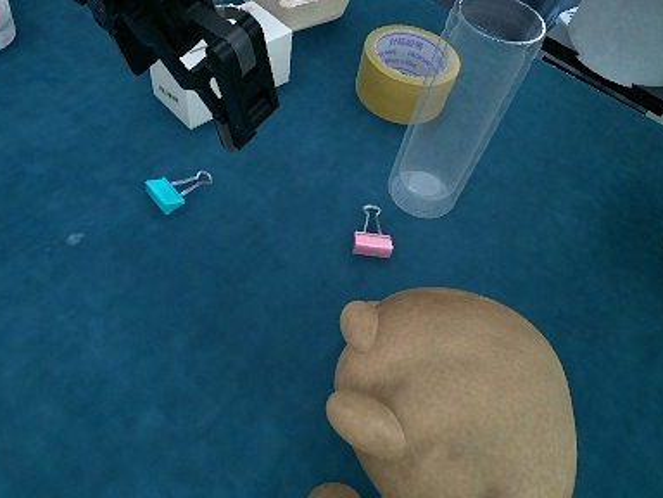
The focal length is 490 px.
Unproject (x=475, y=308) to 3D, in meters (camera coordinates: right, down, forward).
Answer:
(0.080, 0.033, 0.276)

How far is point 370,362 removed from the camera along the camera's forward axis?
267 mm

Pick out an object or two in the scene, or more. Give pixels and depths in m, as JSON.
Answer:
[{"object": "brown plush toy", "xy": [451, 402], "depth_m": 0.227}, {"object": "turquoise binder clip", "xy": [164, 199], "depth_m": 0.396}, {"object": "pink binder clip", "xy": [366, 242], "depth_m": 0.406}, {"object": "clear cylindrical container", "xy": [453, 95], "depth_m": 0.343}]

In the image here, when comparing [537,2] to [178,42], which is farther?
[537,2]

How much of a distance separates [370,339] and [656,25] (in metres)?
0.532

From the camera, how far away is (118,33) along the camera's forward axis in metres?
0.285

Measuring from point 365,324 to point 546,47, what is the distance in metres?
0.535

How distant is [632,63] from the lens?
58.7 centimetres

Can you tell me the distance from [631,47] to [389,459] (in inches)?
22.64

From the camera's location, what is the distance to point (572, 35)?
0.633m

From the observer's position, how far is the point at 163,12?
0.686ft

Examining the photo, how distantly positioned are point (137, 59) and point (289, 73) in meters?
0.230

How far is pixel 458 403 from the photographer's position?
0.739 feet

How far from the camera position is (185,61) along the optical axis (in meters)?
0.423

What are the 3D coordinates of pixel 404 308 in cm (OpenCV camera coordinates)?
(4.3, 3.5, 28.7)

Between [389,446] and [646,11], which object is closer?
[389,446]

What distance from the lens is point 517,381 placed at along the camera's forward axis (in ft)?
0.759

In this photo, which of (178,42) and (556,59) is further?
(556,59)
